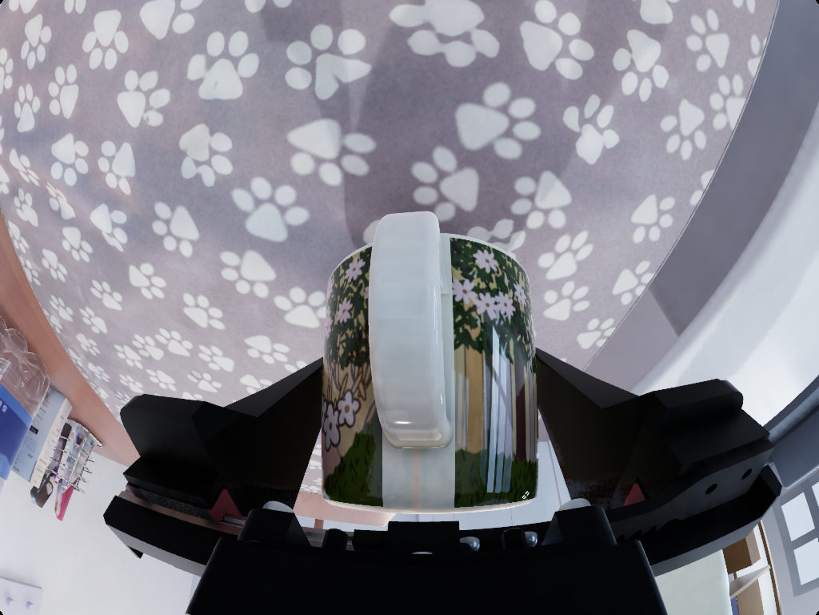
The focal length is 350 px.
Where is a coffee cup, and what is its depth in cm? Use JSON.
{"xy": [399, 382], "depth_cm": 6.2}
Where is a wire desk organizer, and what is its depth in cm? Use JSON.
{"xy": [96, 442], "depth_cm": 42.6}
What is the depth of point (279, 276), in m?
0.17
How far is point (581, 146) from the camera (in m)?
0.13
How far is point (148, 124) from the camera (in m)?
0.12
